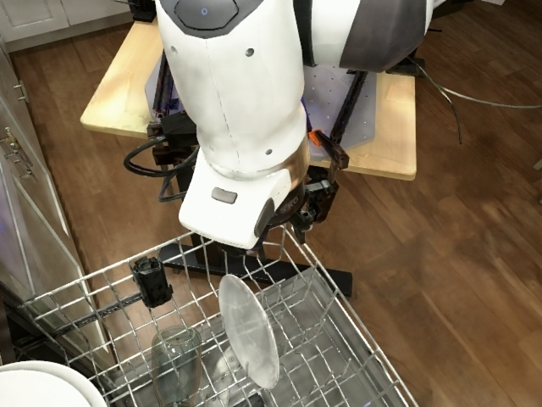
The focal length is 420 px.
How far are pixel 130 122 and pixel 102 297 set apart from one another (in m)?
0.823

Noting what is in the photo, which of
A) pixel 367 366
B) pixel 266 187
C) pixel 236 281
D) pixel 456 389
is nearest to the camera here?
pixel 266 187

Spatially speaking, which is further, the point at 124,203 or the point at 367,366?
the point at 124,203

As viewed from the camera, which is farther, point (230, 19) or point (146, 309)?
point (146, 309)

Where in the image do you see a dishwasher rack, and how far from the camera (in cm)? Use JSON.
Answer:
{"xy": [149, 281], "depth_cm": 75.8}

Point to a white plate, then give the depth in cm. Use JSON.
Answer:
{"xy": [245, 307], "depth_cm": 73.0}

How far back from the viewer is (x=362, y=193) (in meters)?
1.762

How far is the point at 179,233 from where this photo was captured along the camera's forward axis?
161.5 centimetres

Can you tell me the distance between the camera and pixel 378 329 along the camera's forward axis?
143.6cm

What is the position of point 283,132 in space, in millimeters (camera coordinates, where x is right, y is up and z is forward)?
(9, 50, 303)

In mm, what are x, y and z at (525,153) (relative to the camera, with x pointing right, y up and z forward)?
(1160, 230, 1935)

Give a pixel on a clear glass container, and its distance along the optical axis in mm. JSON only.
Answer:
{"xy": [173, 364], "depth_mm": 634}

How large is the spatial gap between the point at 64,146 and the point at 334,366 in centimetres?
144.1

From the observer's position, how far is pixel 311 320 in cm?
124.4

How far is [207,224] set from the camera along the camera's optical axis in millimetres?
328

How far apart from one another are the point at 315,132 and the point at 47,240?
0.723 meters

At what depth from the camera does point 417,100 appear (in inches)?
83.00

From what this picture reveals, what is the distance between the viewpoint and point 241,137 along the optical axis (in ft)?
0.942

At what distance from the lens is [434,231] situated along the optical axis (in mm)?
1672

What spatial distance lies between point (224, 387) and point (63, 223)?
92.3 centimetres

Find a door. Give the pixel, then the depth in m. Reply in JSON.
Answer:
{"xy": [52, 268], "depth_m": 0.990}
